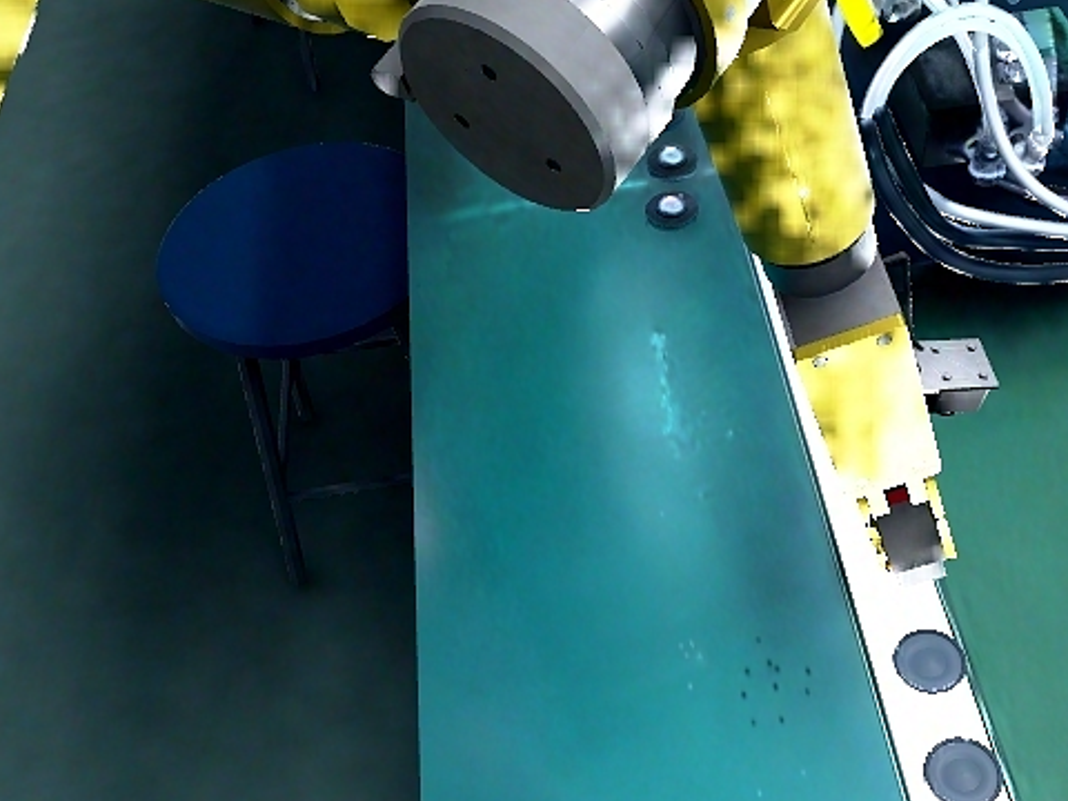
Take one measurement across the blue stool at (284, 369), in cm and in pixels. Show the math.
True size ≈ 53.3 cm
Endpoints: (279, 151), (289, 580)
Size in the image = sqrt((289 - 279)^2 + (580 - 151)^2) = 429 px
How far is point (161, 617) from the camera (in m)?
1.503
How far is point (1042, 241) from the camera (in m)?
0.640
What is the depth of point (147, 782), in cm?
136.9
